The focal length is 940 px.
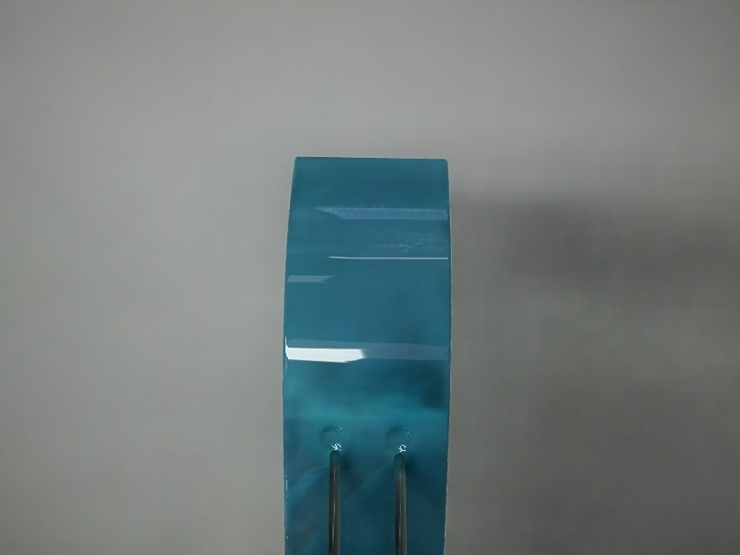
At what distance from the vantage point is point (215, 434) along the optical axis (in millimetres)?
226

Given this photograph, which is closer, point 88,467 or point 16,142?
point 16,142

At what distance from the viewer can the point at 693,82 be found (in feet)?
0.678

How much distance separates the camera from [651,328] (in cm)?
22.8

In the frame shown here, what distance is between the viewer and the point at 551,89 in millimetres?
204

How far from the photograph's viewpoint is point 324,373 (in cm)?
12.2

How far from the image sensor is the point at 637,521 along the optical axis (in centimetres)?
24.9

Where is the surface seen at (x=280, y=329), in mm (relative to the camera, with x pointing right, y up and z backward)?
(-21, -12, -218)

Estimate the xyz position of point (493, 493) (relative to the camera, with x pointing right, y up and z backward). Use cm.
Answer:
(3.2, -5.5, -24.1)

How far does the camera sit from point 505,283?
0.220 metres

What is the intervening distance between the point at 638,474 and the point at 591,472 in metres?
0.013

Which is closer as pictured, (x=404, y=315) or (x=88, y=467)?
(x=404, y=315)

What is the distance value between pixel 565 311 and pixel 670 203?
0.114ft

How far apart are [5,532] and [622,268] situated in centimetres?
16.3

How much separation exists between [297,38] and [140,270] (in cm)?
6.2

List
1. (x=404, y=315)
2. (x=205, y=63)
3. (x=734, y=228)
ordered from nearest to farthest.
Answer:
(x=404, y=315) < (x=205, y=63) < (x=734, y=228)

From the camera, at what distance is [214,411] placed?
0.735 feet
